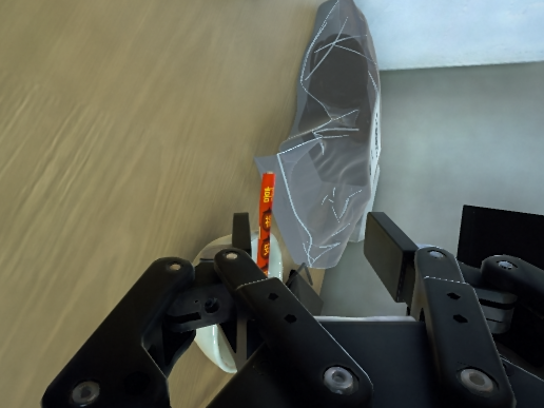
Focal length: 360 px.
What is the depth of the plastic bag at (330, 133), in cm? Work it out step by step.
Physical size ≈ 32.2 cm
Endpoints: (284, 241), (372, 39)
Size in the image = sqrt((372 - 284)^2 + (241 - 39)^2) = 220 px
Depth = focal length * physical size / size in the image = 360 * 32.2 / 220 = 52.7 cm
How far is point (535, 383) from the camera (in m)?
0.075
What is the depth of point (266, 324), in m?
0.084
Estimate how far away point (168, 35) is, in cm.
29.9
